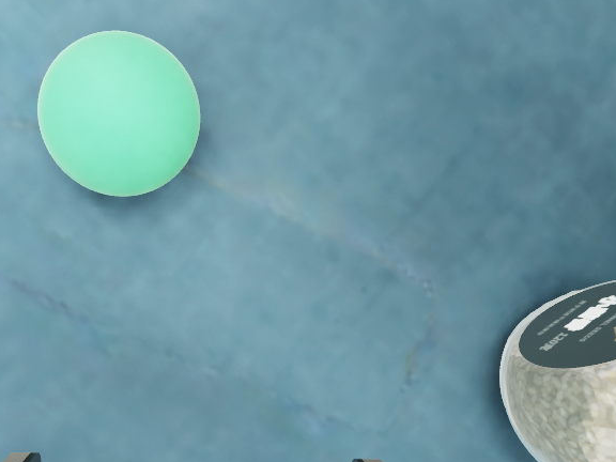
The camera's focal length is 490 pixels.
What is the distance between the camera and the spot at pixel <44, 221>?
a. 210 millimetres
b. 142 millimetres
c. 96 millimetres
a. 210 millimetres
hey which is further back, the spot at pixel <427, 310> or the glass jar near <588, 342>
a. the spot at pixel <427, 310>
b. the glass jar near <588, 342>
a. the spot at pixel <427, 310>
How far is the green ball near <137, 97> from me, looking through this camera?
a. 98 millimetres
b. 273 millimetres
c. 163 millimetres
c. 163 millimetres
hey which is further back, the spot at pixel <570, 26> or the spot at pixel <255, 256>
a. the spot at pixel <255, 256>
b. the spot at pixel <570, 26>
b. the spot at pixel <570, 26>
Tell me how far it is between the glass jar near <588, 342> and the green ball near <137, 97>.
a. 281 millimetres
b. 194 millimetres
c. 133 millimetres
b. 194 millimetres
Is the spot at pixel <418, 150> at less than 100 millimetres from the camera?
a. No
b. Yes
a. No
